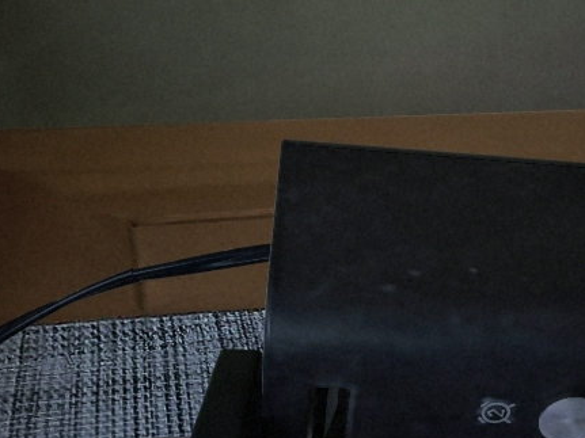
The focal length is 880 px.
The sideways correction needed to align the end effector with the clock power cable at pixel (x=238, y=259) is 50 mm to the left.
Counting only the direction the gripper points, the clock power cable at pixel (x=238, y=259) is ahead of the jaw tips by 25 mm.
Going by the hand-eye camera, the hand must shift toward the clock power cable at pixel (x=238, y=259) up.
